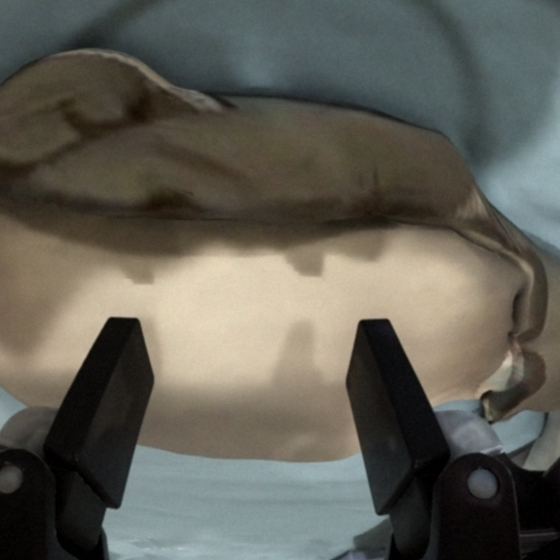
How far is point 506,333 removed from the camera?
0.407 ft

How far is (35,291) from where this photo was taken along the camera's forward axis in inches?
3.95

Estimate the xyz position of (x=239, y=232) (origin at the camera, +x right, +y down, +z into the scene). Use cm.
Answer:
(-1.2, -1.5, 10.3)

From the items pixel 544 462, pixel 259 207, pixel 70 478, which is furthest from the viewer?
pixel 544 462

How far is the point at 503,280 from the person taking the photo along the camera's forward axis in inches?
4.27

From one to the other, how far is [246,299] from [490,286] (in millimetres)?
91

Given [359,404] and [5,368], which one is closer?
[359,404]

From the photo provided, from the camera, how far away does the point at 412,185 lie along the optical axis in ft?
0.274

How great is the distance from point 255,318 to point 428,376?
3.10 inches

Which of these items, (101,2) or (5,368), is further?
(5,368)

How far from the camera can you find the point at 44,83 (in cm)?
5.9

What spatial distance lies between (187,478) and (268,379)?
146 millimetres

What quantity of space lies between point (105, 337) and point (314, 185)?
0.055 m

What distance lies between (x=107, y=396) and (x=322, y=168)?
0.214ft

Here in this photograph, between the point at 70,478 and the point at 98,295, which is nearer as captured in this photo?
the point at 70,478

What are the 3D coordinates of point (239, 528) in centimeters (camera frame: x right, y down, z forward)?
(-3.4, 24.8, 27.2)

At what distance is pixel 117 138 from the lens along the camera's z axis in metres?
0.063

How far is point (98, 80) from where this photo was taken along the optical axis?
6.5cm

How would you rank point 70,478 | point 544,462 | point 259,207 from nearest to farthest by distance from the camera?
point 70,478, point 259,207, point 544,462

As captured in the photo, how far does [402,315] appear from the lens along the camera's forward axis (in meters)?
0.118

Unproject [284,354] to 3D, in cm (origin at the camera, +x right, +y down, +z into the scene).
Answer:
(0.2, 2.7, 12.2)

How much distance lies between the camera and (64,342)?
0.110 meters

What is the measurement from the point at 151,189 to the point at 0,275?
86 millimetres
